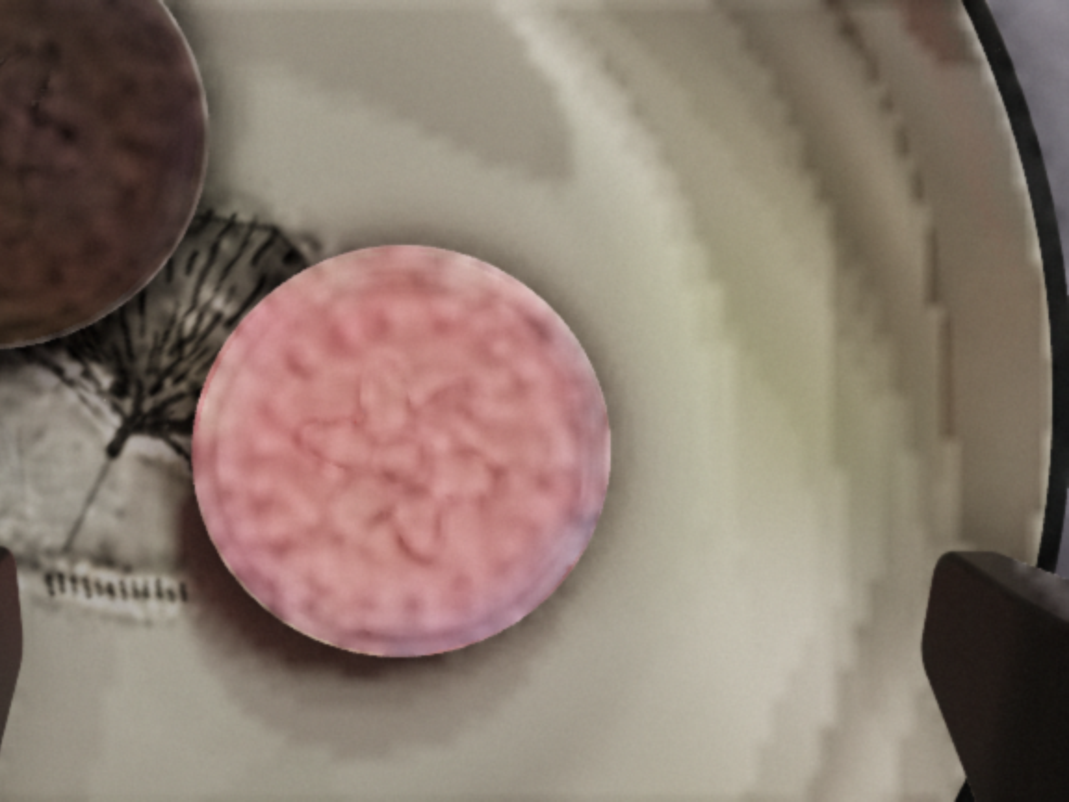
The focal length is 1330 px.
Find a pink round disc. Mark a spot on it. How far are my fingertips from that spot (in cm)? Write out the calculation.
Where the fingertips would meet: at (471, 610), depth ~ 11.0 cm
Pink round disc: at (418, 439), depth ~ 14.4 cm
Ahead = object depth - fingertip depth = 14.4 - 11.0 = 3.4 cm
Right of the fingertips ~ -0.3 cm
Down from the fingertips ~ -1.3 cm
Straight-line distance = sqrt(ahead**2 + right**2 + down**2) = sqrt(3.4**2 + (-0.3)**2 + (-1.3)**2) = 3.7 cm
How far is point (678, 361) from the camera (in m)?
0.15
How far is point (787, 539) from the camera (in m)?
0.15
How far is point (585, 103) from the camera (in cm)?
14.3
